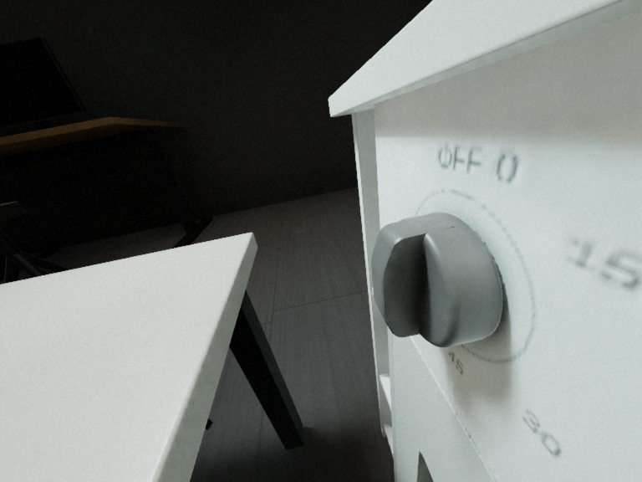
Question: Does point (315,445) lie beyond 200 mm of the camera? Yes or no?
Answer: Yes.

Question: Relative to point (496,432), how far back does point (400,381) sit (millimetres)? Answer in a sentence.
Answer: My estimate is 98 mm.

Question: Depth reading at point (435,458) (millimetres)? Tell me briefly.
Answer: Close to 124 mm.

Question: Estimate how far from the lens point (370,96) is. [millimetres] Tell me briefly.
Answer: Maybe 82 mm.

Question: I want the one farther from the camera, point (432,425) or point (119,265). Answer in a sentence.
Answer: Point (119,265) is the farther one.

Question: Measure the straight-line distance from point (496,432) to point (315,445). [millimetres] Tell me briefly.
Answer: Best guess: 498 mm.

